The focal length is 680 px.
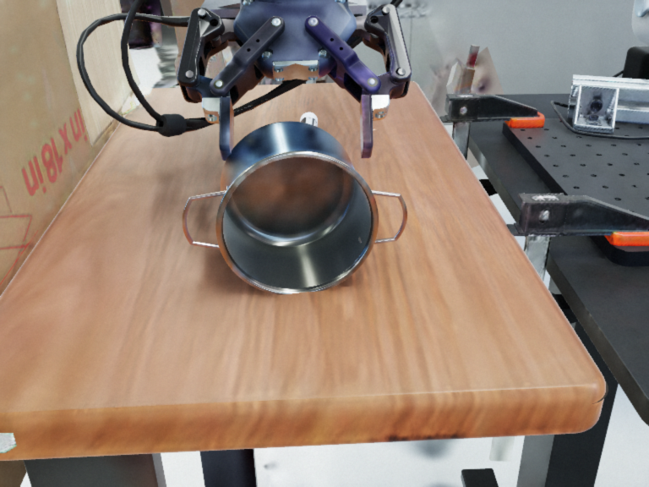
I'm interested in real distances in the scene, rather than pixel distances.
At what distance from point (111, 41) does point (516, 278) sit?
0.549 metres

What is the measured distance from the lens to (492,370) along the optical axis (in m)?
0.355

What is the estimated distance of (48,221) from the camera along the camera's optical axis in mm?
542

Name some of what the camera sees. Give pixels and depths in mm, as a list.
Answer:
- orange black clamp (559, 221): 486 mm
- silver metal container (300, 194): 466 mm

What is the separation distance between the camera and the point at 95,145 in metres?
0.674

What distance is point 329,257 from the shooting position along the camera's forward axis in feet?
1.477

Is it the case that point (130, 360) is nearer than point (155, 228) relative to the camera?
Yes

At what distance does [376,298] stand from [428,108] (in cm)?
39.6

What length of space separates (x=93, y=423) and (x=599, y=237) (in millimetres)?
379

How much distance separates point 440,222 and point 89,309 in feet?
0.835

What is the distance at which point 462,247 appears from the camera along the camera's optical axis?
1.553ft

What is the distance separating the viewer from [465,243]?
479mm

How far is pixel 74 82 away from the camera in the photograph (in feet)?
2.064

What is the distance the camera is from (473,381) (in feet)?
1.140

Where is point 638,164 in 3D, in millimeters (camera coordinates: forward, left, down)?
(632, -292, -74)

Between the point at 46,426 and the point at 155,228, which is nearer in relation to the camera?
the point at 46,426

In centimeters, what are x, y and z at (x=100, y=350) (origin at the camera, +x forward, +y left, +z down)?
(37.7, 12.4, 5.9)
